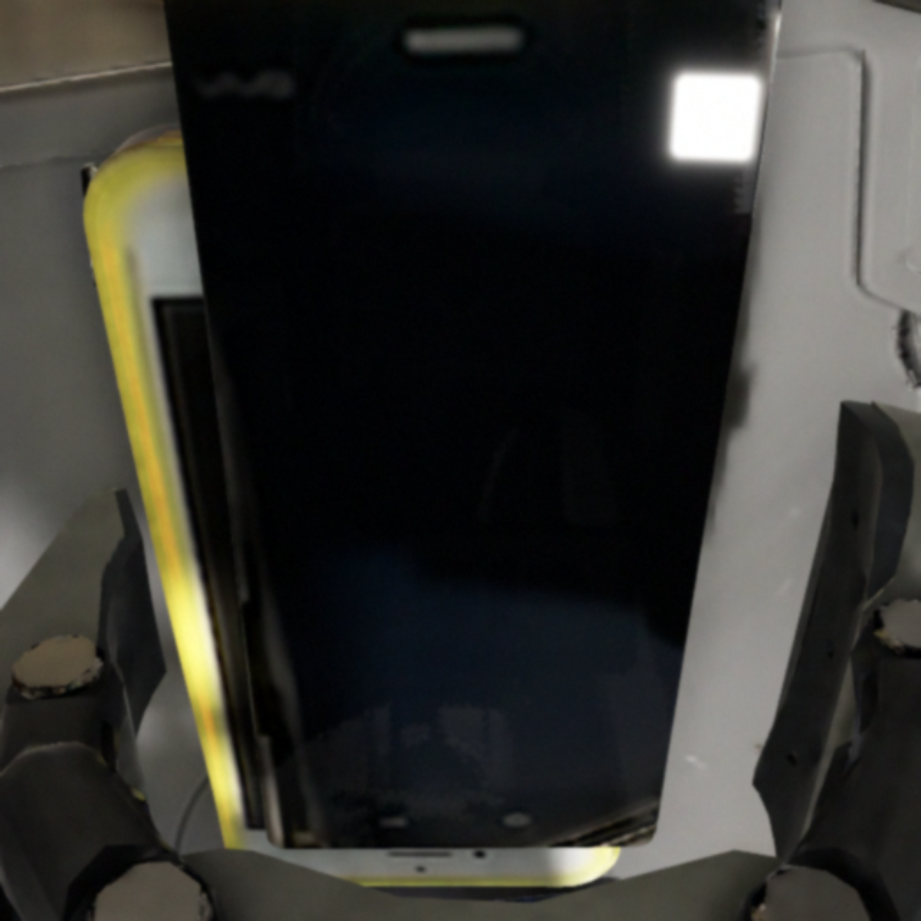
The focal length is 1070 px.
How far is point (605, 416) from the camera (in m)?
0.142
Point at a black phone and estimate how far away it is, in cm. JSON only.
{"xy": [410, 268], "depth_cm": 13.1}
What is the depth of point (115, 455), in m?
0.171
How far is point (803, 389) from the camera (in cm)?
16.6
